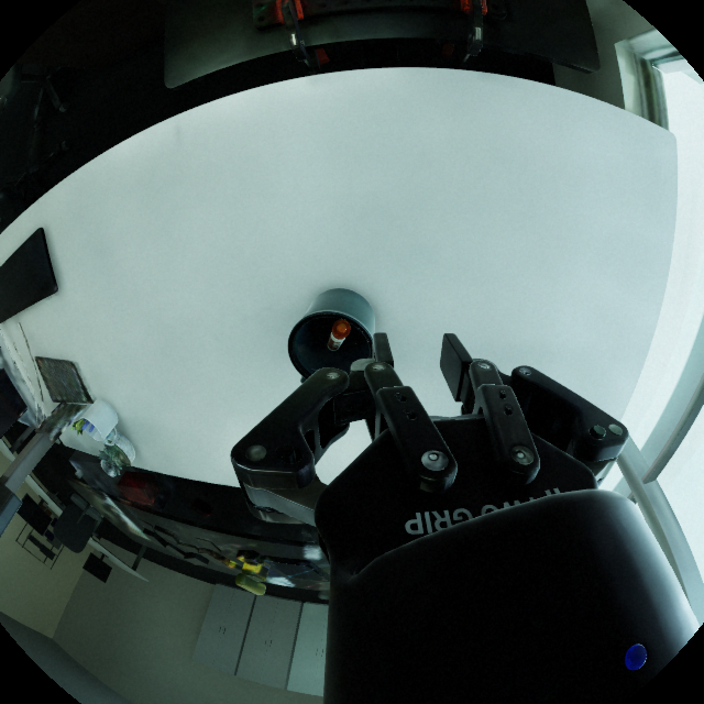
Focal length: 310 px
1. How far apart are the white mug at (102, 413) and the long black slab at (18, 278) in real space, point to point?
44.7 cm
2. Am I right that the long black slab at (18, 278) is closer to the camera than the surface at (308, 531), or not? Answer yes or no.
Yes
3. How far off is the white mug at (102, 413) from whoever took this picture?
58.8 cm
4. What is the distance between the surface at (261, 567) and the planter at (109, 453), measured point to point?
92.1 cm
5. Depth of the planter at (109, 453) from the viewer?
62.2 cm
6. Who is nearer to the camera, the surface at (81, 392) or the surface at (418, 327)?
The surface at (418, 327)
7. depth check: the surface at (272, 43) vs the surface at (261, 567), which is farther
The surface at (261, 567)
